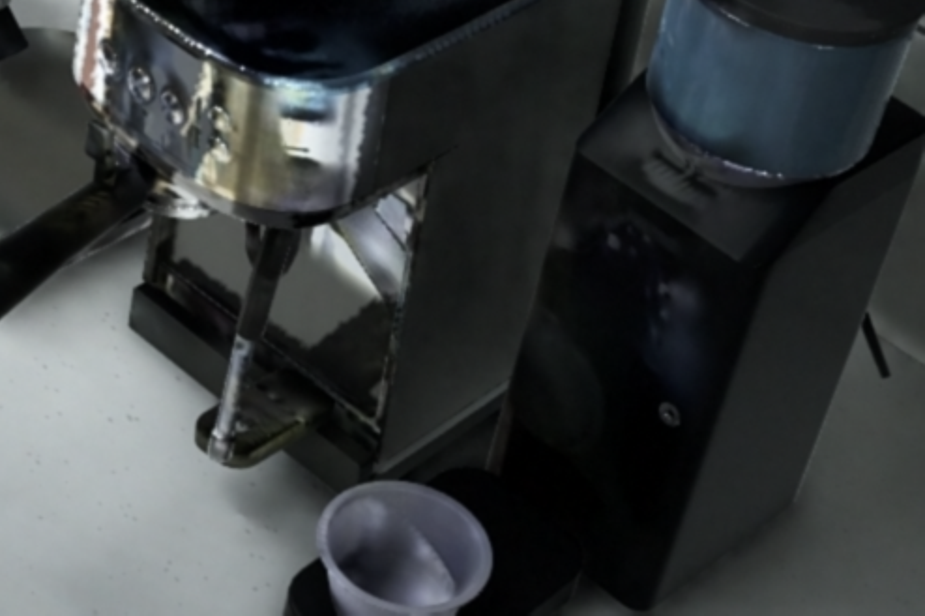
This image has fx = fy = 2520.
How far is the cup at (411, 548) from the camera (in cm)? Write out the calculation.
Real span ≈ 8.5 cm
Edge pixels: (318, 548), (490, 548)
Span in the image = 490 − 318 = 172 px
Distance from the camera = focal length × real span / span in the image = 2520 × 8.5 / 172 = 124.5 cm
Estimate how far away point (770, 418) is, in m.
1.26
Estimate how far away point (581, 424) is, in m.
1.26
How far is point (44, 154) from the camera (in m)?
1.41
